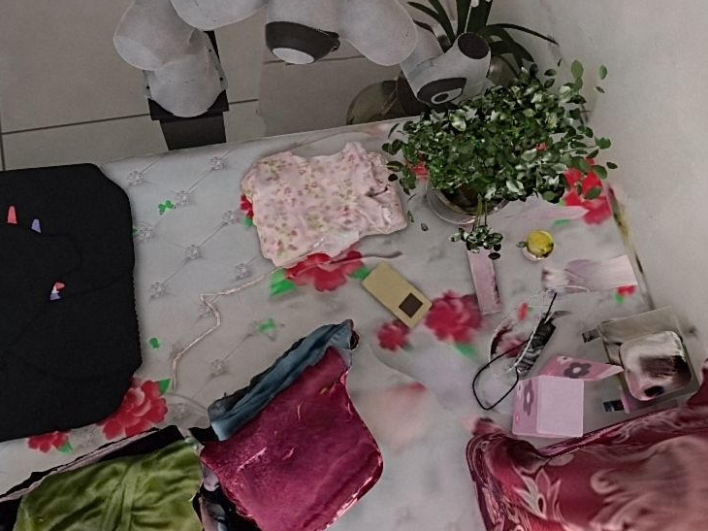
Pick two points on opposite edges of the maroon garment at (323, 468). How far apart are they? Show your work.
Real span: about 22.7 cm
Opposite edges: (270, 400), (352, 505)
Apparent span = sqrt((352 - 270)^2 + (505 - 400)^2) = 133 px
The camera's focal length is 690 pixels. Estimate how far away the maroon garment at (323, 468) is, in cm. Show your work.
Distance = focal length * real span / apparent span = 690 * 22.7 / 133 = 117.8 cm
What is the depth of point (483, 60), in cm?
143.2
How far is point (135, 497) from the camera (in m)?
1.13
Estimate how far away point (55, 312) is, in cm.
139.1
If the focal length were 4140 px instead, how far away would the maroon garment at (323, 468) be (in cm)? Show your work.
Distance = focal length * real span / apparent span = 4140 * 22.7 / 133 = 706.6 cm
